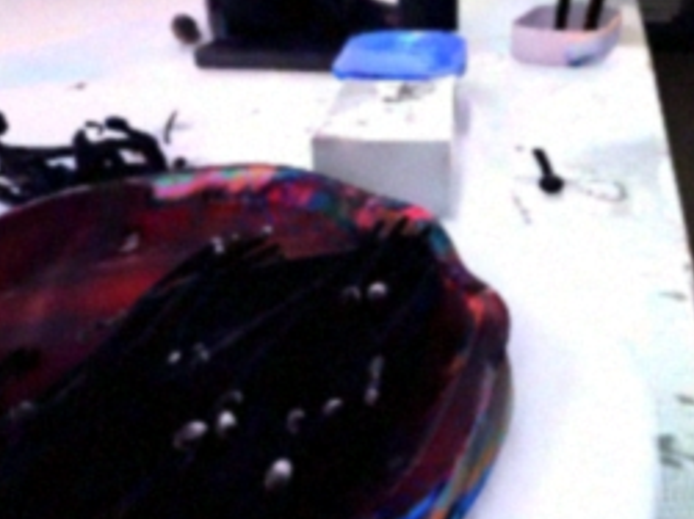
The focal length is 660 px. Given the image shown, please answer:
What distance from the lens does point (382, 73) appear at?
0.444m

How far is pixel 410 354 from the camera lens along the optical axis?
0.779 ft

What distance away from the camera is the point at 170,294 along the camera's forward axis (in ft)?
0.847

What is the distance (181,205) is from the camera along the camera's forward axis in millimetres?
357

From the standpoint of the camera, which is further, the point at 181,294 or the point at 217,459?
the point at 181,294

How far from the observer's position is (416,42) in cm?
52.1

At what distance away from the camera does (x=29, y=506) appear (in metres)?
0.185

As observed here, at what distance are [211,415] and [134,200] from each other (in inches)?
7.72

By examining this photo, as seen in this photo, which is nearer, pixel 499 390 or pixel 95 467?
pixel 95 467

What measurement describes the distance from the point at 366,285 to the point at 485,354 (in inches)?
2.08

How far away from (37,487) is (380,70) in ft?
1.155

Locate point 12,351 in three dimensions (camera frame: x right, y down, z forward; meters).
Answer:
(-0.133, 0.036, 0.272)

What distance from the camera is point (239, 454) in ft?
0.608

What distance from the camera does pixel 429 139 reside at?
344 mm

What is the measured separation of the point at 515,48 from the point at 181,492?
55.8cm

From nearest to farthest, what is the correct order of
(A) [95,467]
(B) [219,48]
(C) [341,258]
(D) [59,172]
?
(A) [95,467]
(C) [341,258]
(D) [59,172]
(B) [219,48]

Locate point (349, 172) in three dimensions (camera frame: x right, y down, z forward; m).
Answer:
(0.002, -0.048, 0.359)
